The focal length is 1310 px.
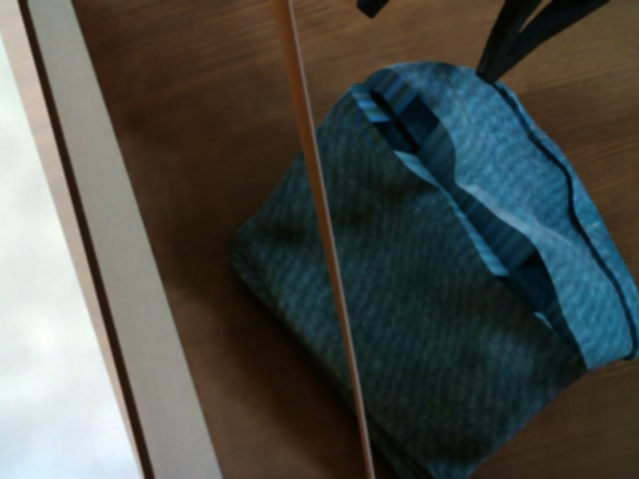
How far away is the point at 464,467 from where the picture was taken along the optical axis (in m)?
0.645

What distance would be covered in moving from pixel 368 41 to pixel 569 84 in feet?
0.392

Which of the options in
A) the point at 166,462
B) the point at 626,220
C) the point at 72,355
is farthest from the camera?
the point at 72,355

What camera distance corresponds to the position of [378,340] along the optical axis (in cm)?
65.5

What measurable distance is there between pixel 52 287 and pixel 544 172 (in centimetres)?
93.9

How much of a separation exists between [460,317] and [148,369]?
0.370m

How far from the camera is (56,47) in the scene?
0.274 metres

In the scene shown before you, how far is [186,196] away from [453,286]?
0.621 feet

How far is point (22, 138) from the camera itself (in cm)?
157.6

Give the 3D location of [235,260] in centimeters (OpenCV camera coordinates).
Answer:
(-4.5, 1.1, 70.8)

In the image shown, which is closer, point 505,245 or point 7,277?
point 505,245

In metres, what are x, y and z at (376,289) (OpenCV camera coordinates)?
(0.029, 0.025, 0.659)

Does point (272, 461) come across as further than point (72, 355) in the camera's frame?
No

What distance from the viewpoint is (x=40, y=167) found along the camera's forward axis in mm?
1561

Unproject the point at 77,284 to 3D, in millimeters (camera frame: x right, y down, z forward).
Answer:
(-280, 52, 1506)

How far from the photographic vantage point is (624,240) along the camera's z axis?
0.728 m

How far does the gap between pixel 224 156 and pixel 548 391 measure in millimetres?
242

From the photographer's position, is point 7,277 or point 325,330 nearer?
point 325,330

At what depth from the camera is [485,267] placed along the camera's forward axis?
60.6 cm

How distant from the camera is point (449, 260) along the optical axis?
2.026 ft

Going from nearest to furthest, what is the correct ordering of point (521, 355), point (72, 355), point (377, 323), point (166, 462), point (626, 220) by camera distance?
1. point (166, 462)
2. point (521, 355)
3. point (377, 323)
4. point (626, 220)
5. point (72, 355)

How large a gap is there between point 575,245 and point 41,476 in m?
0.917

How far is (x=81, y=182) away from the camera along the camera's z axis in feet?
0.730
